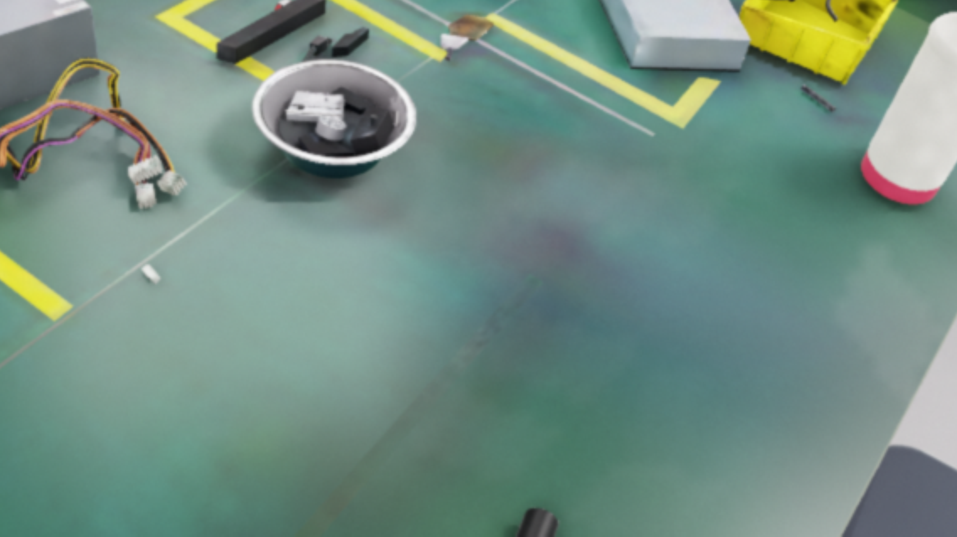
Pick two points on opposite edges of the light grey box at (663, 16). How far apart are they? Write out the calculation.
Real size ≈ 17.0 cm
Edge pixels: (604, 13), (741, 20)
Apparent size = √((741 - 604)² + (20 - 13)²) = 137 px
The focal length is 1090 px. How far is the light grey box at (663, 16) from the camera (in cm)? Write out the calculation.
Depth = focal length × real size / apparent size = 1090 × 17.0 / 137 = 135.3 cm
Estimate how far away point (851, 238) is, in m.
1.173
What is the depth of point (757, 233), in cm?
115.2
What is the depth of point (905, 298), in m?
1.122
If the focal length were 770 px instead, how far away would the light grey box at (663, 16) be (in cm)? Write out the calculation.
Depth = focal length × real size / apparent size = 770 × 17.0 / 137 = 95.5 cm
